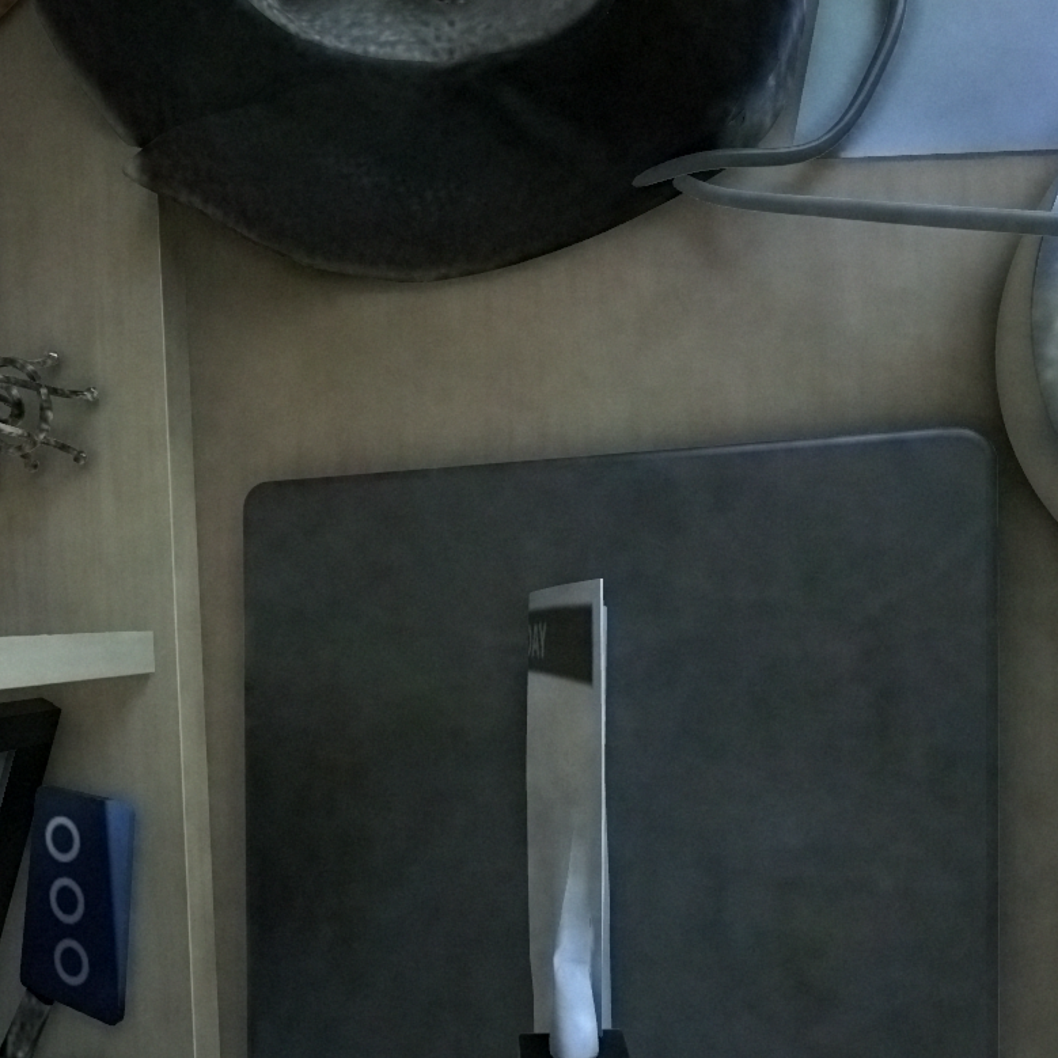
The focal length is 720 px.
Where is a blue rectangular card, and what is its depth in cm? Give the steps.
Position in the image: (80, 884)
Opposite edges: (70, 1007), (88, 793)
Span in pixels = sqrt((88 - 70)^2 + (1007 - 793)^2) = 215 px
Physical span ≈ 9.4 cm
Distance = focal length * physical span / span in pixels = 720 * 9.4 / 215 = 31.5 cm
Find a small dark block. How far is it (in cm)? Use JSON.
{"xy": [11, 1049], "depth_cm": 31.8}
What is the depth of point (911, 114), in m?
0.211
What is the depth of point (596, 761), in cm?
14.8
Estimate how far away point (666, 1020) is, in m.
0.222
